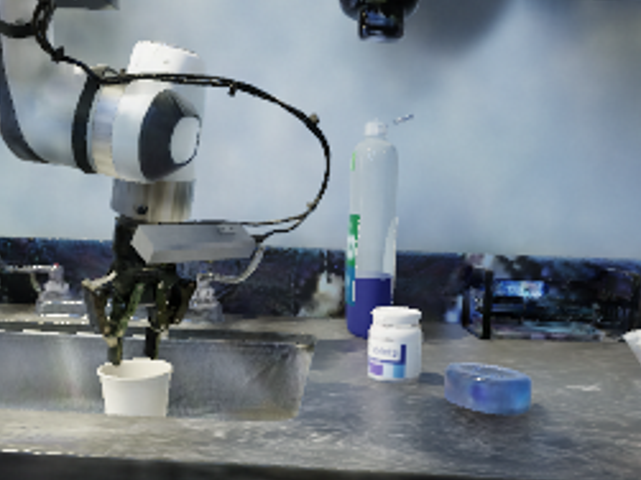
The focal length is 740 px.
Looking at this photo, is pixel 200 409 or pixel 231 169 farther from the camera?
pixel 231 169

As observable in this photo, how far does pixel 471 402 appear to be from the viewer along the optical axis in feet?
1.911

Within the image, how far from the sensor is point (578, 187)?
1.048 metres

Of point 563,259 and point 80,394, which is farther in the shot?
point 563,259

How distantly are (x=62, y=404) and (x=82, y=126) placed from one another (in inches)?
17.13

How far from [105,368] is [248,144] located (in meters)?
0.382

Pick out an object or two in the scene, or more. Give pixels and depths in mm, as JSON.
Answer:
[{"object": "small white bottle", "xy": [389, 348], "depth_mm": 659}, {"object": "sponge caddy", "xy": [601, 305], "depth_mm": 906}, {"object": "dish soap bottle", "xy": [366, 241], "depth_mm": 876}]

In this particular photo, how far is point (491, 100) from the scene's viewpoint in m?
1.048

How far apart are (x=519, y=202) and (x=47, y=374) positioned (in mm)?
683

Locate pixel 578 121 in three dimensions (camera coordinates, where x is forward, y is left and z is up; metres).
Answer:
(1.045, -0.356, 0.163)

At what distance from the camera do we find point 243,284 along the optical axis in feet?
3.454

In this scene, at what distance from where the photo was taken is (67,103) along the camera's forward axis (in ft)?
2.162

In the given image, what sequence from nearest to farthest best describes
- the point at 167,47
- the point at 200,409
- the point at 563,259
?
the point at 167,47
the point at 200,409
the point at 563,259

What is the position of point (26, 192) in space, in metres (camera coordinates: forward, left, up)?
(1.079, 0.435, 0.069)

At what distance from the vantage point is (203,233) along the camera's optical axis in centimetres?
76.2

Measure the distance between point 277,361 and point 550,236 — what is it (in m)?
0.431

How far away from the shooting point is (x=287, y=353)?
0.917m

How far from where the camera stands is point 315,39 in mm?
1054
